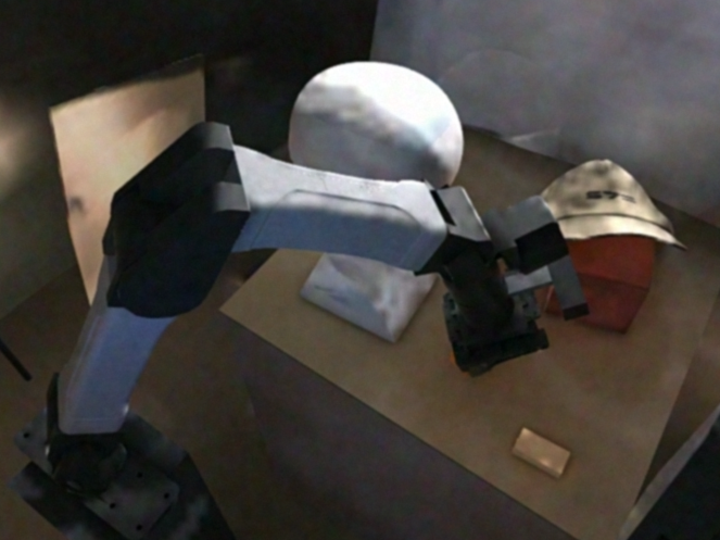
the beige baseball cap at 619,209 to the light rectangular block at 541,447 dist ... 30.9 cm
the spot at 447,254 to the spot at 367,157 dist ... 14.2 cm
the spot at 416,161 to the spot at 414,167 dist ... 0.7 cm
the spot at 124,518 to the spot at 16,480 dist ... 14.2 cm
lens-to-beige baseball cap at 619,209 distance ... 83.3 cm
